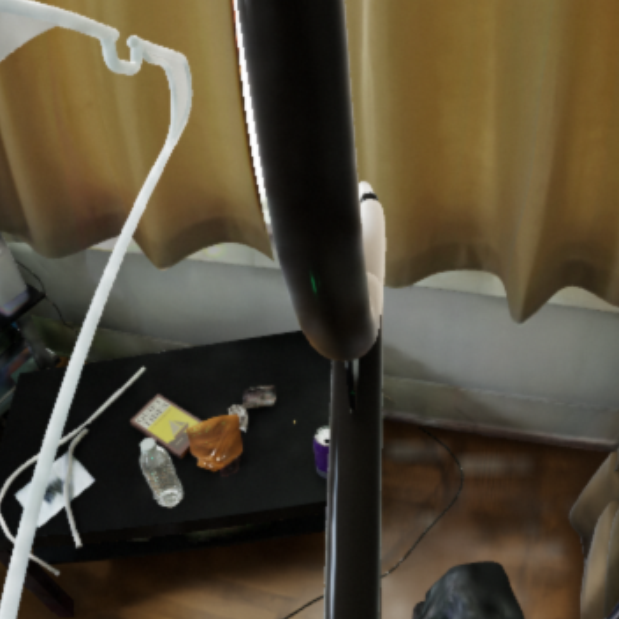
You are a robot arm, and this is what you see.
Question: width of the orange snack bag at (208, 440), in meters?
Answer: 0.12

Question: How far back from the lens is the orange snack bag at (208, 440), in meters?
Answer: 1.27

